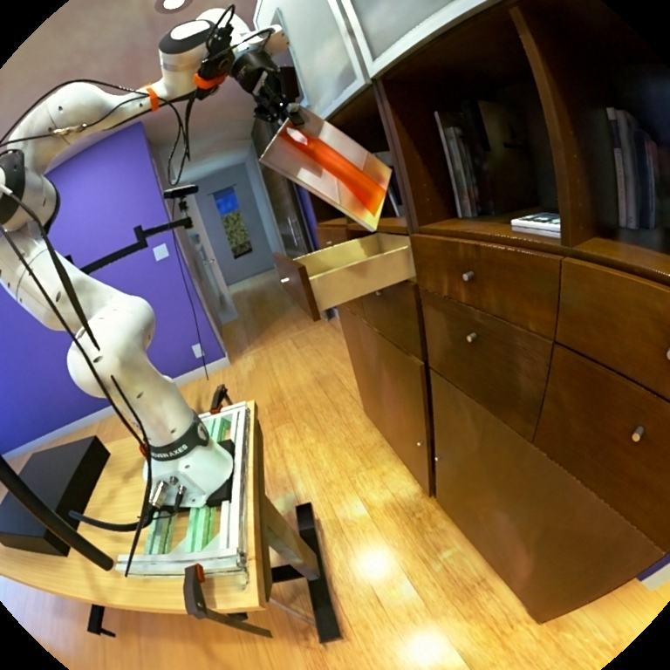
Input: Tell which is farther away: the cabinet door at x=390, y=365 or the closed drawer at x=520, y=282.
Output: The cabinet door.
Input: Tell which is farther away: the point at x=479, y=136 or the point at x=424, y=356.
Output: The point at x=424, y=356.
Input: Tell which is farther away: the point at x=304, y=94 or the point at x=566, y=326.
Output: The point at x=304, y=94.
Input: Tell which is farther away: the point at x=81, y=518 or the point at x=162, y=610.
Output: The point at x=81, y=518.
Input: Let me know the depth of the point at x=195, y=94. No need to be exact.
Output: 14 in.
